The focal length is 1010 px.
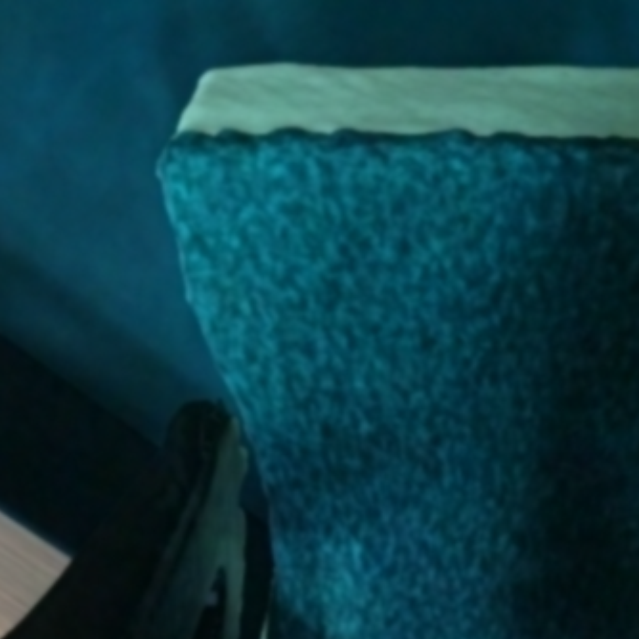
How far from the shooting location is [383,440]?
0.091 m

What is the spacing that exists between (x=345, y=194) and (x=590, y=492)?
3.6 centimetres

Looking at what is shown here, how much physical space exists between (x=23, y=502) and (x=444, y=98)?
16.9 centimetres

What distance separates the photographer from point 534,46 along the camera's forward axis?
0.200 m

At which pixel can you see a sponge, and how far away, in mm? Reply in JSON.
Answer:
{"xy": [607, 301], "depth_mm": 82}

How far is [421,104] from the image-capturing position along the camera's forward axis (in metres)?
0.086

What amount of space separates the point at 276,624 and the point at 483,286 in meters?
0.043

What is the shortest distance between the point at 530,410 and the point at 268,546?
0.616ft

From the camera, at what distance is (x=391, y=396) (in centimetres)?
8.8

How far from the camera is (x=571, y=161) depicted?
77 millimetres

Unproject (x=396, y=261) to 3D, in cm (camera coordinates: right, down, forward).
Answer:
(0.6, -0.5, 8.2)

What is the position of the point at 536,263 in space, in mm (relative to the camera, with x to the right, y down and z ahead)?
(18, -5, 82)

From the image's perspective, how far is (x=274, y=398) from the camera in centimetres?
9.0

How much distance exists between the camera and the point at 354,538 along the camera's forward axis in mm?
96

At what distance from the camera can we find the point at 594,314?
0.083 m
